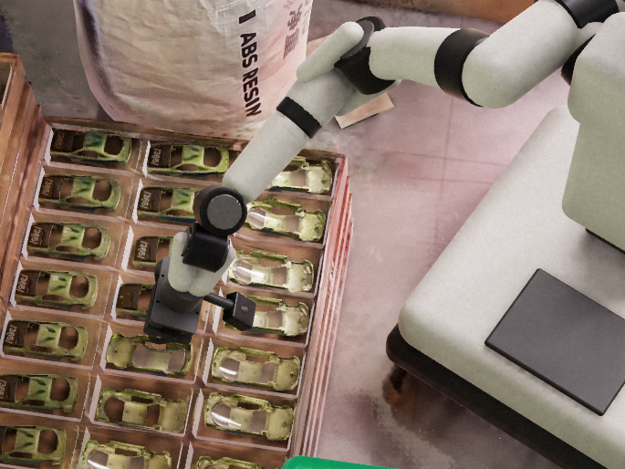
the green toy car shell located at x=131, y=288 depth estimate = 2.95 m
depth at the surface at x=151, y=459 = 2.84 m
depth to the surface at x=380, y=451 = 3.08 m
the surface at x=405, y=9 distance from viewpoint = 3.45 m
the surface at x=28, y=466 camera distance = 2.84 m
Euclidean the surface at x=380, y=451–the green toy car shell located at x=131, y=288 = 0.46 m
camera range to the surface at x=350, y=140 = 3.33 m
